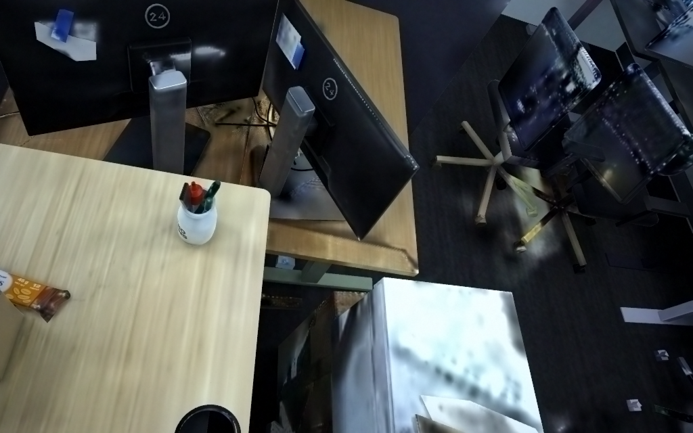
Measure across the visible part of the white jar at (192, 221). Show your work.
Actual size ≈ 6.4 cm
Endpoints: (177, 223), (216, 219)
Size in the image = √((216 - 177)² + (223 - 219)²) = 39 px
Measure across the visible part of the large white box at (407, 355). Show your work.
Actual size ≈ 44.4 cm
Endpoints: (331, 355), (525, 355)
Size in the image = 525 - 331 = 194 px
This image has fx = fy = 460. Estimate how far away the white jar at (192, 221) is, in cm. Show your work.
Depth = focal length × actual size / size in the image = 460 × 6.4 / 39 = 75.5 cm
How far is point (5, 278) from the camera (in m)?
0.669
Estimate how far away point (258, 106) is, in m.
1.357
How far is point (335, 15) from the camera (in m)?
1.679
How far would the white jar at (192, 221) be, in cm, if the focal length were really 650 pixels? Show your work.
Depth = focal length × actual size / size in the image = 650 × 6.4 / 39 = 106.7 cm
